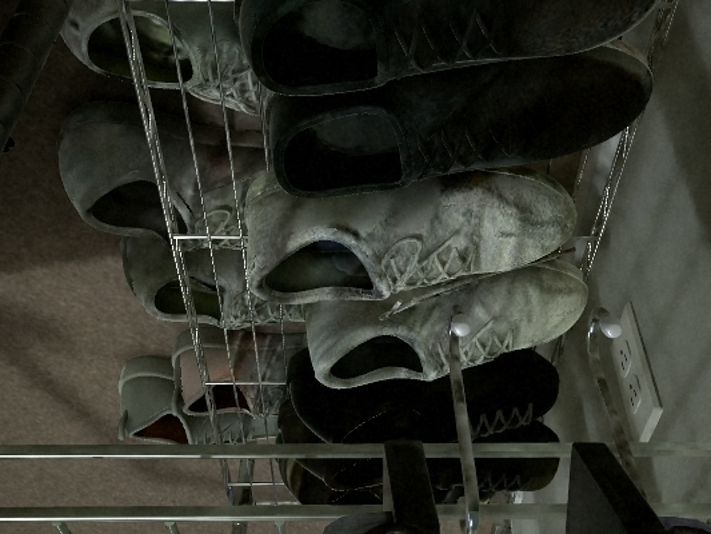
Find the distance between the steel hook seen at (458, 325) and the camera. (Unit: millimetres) 239 millimetres.
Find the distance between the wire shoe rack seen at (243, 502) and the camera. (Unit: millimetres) 1169 millimetres.
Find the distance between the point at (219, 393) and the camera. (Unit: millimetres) 1130 millimetres.
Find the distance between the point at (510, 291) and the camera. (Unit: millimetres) 740 millimetres.
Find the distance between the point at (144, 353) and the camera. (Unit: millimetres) 1146 millimetres.
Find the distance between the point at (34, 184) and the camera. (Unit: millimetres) 914 millimetres.
